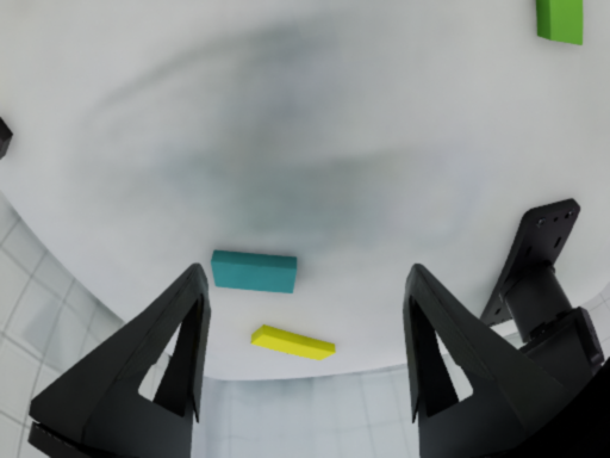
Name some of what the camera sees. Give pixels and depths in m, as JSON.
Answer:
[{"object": "yellow block", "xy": [266, 339], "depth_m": 0.277}, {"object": "teal block", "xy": [279, 277], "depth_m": 0.202}]

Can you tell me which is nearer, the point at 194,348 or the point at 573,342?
the point at 194,348

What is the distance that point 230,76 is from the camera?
11.8cm

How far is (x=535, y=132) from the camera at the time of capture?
0.430ft

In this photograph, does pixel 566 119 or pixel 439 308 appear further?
pixel 566 119

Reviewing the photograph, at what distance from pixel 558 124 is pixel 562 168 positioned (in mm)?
43

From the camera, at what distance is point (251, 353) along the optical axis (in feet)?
1.110

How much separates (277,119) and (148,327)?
0.112 metres

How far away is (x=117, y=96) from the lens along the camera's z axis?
11.7 centimetres

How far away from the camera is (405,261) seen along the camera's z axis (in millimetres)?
213

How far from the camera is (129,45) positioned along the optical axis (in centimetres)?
10.0

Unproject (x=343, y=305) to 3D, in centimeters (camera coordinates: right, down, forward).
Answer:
(3.6, 7.2, 25.5)

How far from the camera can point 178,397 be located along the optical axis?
3.29 inches

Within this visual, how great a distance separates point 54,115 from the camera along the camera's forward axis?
0.383ft

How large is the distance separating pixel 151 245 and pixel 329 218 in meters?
0.138

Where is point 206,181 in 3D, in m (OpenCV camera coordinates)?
(-0.059, -0.028, 0.160)

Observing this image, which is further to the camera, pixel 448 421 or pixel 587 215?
pixel 587 215

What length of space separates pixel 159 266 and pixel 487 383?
23.6 cm
